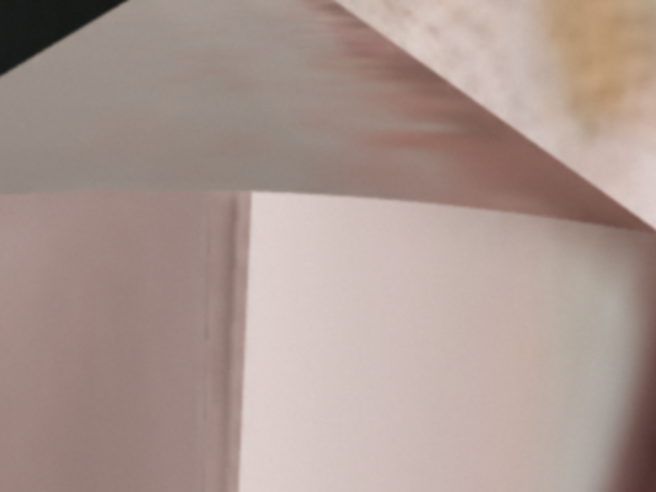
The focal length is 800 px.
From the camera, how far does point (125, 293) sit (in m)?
0.07

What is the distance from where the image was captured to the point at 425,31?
49.7 cm

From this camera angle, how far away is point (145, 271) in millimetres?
86

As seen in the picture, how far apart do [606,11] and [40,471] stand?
526 mm

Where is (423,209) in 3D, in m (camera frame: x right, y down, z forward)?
(0.004, -0.002, 0.036)

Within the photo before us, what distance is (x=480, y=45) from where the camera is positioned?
1.638 ft

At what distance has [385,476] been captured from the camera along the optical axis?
0.135ft

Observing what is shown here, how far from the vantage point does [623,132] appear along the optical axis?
0.50 metres

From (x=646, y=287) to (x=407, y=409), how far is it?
21 mm

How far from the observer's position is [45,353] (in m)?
0.04

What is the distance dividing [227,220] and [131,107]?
1.103 ft

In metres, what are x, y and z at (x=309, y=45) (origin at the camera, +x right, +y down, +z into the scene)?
(-0.001, -0.010, 0.042)

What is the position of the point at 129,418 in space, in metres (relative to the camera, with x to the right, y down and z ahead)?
(-0.019, 0.017, 0.074)

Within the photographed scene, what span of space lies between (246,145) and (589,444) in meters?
0.01

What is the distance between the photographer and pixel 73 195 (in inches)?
1.79

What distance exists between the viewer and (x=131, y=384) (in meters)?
0.07
